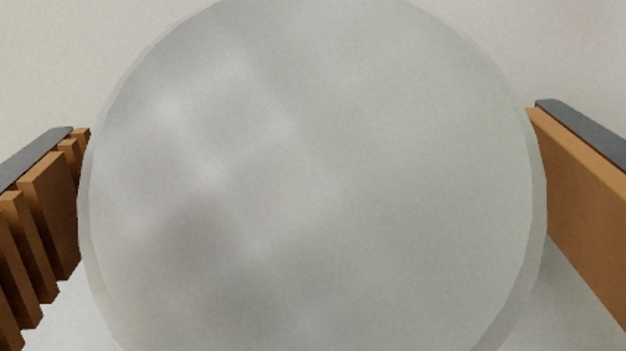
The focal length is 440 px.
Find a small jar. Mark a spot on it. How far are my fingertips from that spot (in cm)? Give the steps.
Where the fingertips would meet: pixel (307, 157), depth ~ 7.4 cm
Small jar: pixel (372, 260), depth ~ 5.0 cm
Ahead = object depth - fingertip depth = 5.0 - 7.4 = -2.4 cm
Right of the fingertips ~ 0.8 cm
Down from the fingertips ~ 1.0 cm
Distance = sqrt(ahead**2 + right**2 + down**2) = sqrt((-2.4)**2 + 0.8**2 + 1.0**2) = 2.7 cm
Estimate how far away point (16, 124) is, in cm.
9.8
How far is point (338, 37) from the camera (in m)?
0.061
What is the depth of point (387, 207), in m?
0.052
